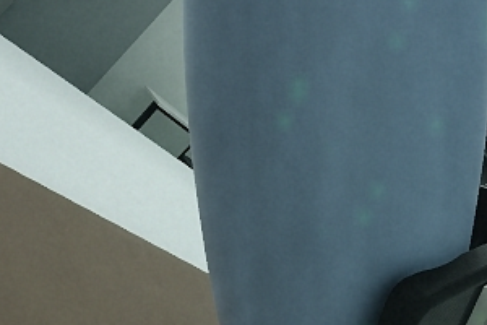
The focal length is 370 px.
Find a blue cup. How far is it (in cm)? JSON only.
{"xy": [283, 109], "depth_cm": 5.7}
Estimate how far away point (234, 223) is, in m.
0.074
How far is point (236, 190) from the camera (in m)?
0.069
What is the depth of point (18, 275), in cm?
33.6
